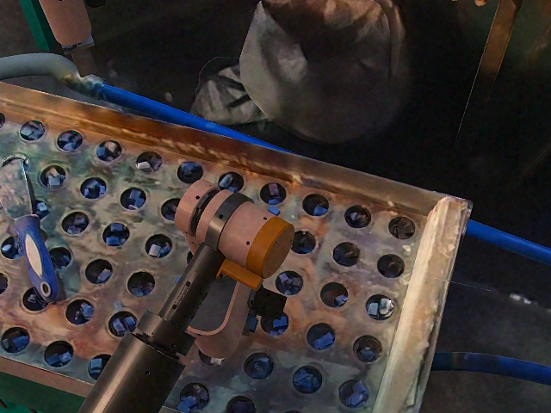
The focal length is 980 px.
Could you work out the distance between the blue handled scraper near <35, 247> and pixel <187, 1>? 1.45 metres
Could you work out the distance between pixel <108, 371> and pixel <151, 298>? 0.36 metres
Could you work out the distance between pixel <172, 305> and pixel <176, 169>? 0.46 metres
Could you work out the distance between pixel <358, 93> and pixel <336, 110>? 0.06 metres
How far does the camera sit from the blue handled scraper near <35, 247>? 1.20 metres
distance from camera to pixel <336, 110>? 2.10 metres
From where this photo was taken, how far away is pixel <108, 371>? 0.83 metres
